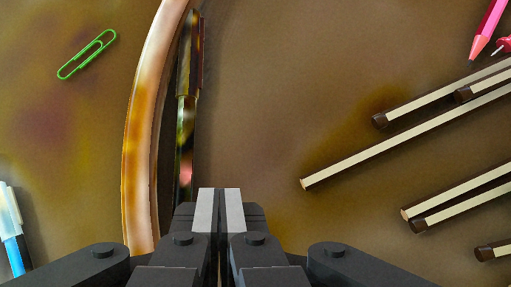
According to the wrist camera, the blue pen at (22, 254) sits relative to the claw's center line at 0.048 meters down.
From where the picture was taken, the striped pencil at (347, 166) is about 0.223 meters away.
Lining my fingers up with the dark pen at (191, 34) takes a sideways move of 0.014 meters left.
